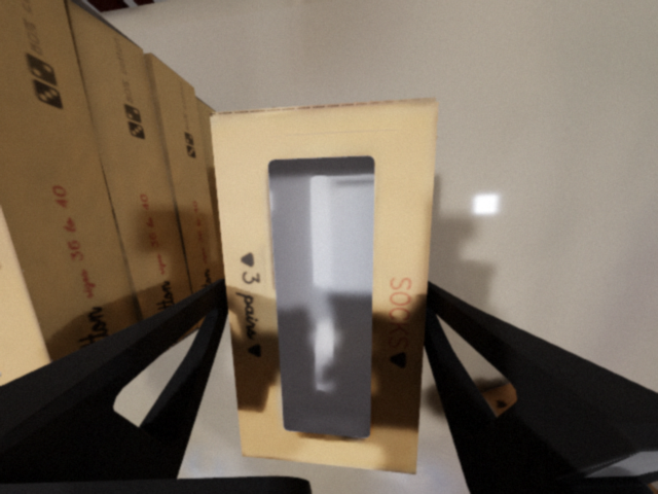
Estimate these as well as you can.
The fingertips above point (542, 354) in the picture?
yes

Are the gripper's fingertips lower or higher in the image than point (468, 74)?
lower

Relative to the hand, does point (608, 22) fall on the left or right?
right

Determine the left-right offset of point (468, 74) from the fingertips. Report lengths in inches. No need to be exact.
right 6

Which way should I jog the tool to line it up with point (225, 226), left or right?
left

